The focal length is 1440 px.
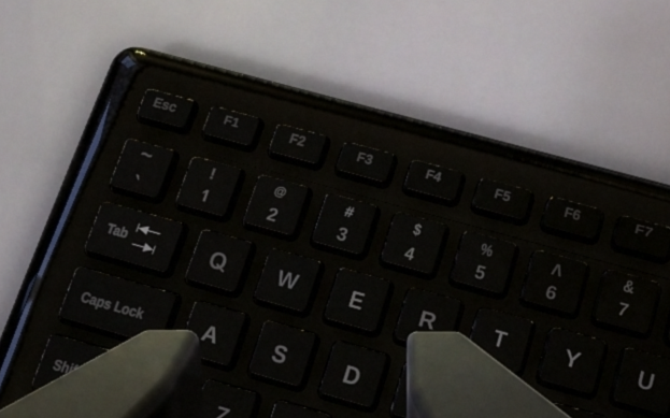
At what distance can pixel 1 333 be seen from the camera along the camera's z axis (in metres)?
0.395

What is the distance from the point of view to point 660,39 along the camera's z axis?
1.387ft

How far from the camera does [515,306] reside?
369 millimetres

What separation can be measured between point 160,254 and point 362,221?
0.053 m

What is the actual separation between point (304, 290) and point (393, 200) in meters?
0.034

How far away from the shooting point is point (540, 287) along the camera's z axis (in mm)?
367

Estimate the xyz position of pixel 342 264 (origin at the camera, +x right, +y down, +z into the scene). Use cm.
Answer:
(0.2, 1.5, 37.6)

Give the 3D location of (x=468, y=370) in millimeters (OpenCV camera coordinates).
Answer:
(9, 11, 97)

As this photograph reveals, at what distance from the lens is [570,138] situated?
1.348 feet

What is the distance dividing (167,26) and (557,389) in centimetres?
16.3

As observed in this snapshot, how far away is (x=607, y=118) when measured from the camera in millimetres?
413

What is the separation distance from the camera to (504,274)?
36.9cm

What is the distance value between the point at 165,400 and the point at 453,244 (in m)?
0.284

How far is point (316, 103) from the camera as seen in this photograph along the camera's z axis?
1.288ft

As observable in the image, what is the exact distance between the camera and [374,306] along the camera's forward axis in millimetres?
369

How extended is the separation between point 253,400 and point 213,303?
0.029 m

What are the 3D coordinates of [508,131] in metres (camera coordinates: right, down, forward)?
(0.050, -0.022, 0.413)
